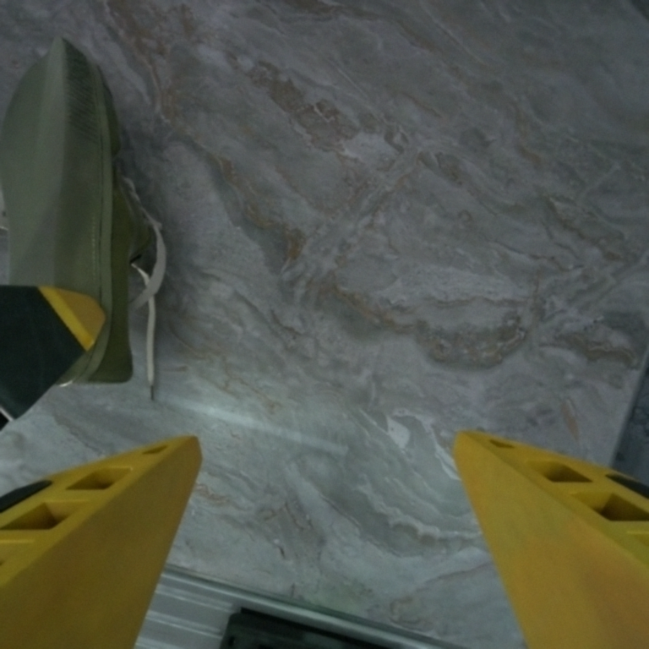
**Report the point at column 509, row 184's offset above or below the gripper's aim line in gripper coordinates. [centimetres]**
Up 11.8 centimetres.

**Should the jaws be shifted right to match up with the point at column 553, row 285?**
Yes.

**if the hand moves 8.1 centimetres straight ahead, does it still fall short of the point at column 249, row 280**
Yes.

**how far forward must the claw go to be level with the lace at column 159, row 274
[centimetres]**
12.8 centimetres.

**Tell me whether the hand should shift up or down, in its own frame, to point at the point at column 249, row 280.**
Up.

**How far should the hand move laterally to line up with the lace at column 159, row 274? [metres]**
Left 0.134 metres.

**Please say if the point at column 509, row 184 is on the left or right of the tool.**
Right.

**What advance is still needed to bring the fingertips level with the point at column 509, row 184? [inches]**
8.4 inches.

